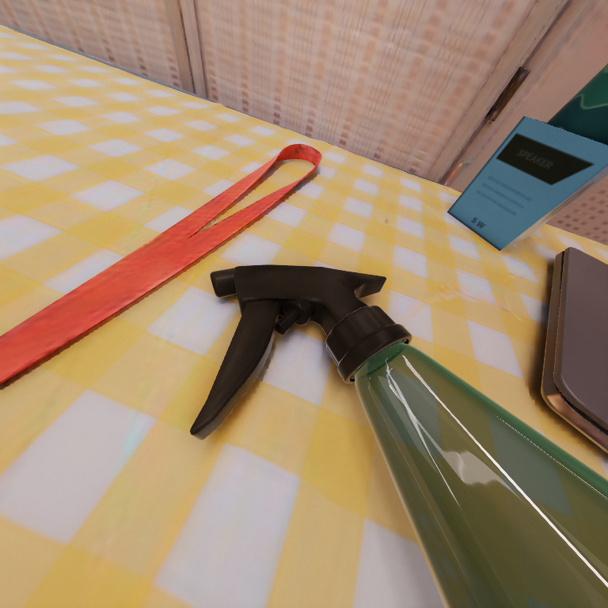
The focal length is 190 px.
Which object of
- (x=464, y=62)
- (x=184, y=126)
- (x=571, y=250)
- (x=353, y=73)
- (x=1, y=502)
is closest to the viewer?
(x=1, y=502)

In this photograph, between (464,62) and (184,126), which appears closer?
(184,126)

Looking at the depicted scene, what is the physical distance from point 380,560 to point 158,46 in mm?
694

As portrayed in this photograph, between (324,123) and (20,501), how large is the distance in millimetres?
503

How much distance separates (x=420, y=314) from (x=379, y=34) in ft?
1.338

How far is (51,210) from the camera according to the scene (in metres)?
0.112

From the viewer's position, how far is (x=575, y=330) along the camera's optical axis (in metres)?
0.114

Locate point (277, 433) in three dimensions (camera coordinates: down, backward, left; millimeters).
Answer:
(48, -72, 10)

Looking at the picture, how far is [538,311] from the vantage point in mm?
147

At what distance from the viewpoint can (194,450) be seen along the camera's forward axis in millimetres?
64

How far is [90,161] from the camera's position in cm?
14.7

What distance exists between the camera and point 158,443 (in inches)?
2.51

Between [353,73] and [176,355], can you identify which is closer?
[176,355]

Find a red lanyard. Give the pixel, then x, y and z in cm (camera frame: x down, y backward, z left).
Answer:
(169, 248), at (-3.2, -11.1, 7.8)

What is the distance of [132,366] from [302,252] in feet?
0.351

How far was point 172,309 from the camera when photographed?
9.2cm

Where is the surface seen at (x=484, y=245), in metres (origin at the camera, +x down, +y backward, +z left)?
(-0.059, -0.194, -0.183)

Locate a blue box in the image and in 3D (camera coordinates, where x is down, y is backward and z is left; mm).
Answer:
[550,169], at (-111, -157, -203)

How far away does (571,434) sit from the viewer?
94mm
